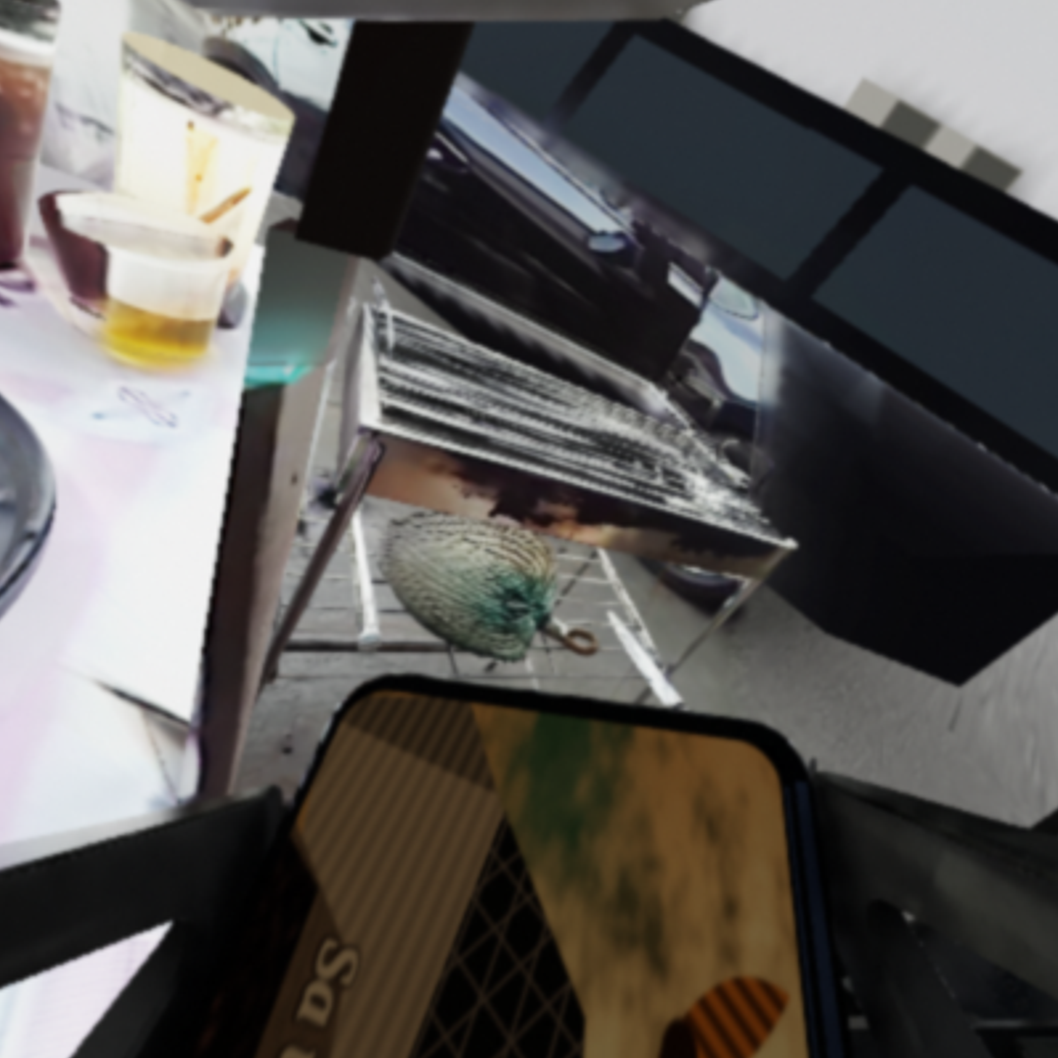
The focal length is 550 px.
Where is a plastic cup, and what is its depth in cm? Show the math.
Location: (147, 285)
Opposite edges: (107, 341), (142, 199)
Size in the image = √((142 - 107)² + (341 - 199)²) = 146 px
Actual size ≈ 9.2 cm
Distance = focal length × actual size / size in the image = 550 × 9.2 / 146 = 34.7 cm
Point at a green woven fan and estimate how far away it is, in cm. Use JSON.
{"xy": [436, 560], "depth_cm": 76.1}
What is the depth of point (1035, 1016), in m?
0.190
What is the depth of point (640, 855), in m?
0.071
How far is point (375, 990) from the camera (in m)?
0.061
